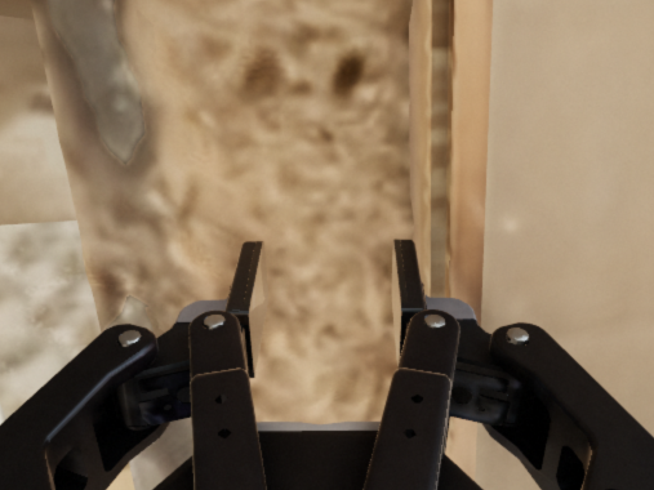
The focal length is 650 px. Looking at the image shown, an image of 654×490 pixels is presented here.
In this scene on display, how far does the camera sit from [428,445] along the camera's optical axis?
0.117m

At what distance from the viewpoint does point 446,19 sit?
0.176 metres

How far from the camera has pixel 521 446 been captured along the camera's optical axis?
150mm

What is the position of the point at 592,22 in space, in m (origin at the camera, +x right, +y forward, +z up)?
(0.062, 0.150, 0.052)

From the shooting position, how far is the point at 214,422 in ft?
0.403

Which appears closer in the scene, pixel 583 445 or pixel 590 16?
pixel 583 445

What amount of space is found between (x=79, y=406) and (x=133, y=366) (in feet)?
0.049

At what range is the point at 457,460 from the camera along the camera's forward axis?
20.8 centimetres

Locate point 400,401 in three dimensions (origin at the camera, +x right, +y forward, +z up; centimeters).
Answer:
(1.4, 12.6, -3.0)

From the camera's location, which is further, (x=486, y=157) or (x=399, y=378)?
(x=486, y=157)

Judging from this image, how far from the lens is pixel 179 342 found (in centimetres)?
15.8

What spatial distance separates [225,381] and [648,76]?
0.124 metres

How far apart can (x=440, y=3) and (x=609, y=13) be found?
4.4cm

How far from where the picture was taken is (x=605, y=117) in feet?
0.526

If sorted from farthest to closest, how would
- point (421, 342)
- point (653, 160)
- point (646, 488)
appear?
point (653, 160), point (421, 342), point (646, 488)

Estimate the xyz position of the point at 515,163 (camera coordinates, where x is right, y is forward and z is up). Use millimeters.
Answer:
(46, 159, 20)

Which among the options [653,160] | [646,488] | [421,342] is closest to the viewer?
[646,488]

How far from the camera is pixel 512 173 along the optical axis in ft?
0.523

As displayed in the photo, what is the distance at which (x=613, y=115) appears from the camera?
16.1cm

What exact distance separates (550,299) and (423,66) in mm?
74

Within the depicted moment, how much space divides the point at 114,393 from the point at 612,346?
0.137 meters
